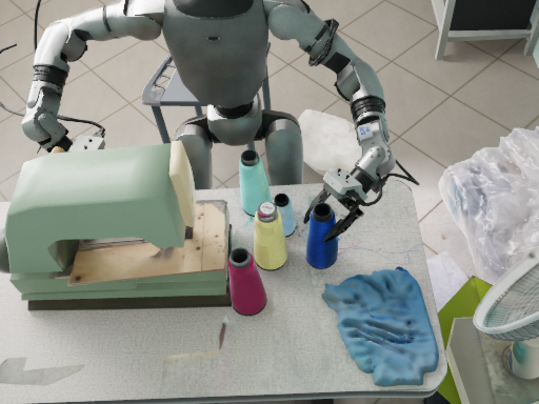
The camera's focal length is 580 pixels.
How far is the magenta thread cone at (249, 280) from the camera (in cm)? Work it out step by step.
True size ≈ 6.0 cm
Opposite edges: (229, 285), (261, 278)
Size in the image = √((261 − 229)² + (285 − 278)²) = 33 px
Depth = focal length × true size / size in the image = 580 × 6.0 / 33 = 105.5 cm
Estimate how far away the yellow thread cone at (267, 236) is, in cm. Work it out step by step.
True size ≈ 6.1 cm
Opposite edges: (254, 236), (285, 236)
Size in the image = 285 − 254 = 31 px
Depth = focal length × true size / size in the image = 580 × 6.1 / 31 = 114.1 cm
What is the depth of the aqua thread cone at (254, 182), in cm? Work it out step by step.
True size ≈ 5.7 cm
Opposite edges: (240, 184), (267, 181)
Size in the image = √((267 − 240)² + (184 − 181)²) = 27 px
Depth = focal length × true size / size in the image = 580 × 5.7 / 27 = 122.4 cm
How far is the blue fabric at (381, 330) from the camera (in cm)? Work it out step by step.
True size ≈ 22.1 cm
Opposite edges: (365, 274), (398, 384)
Size in the image = √((398 − 365)² + (384 − 274)²) = 115 px
Depth = focal length × true size / size in the image = 580 × 22.1 / 115 = 111.5 cm
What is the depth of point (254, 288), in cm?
107.8
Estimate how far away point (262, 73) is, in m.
1.24
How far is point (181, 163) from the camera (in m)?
0.97
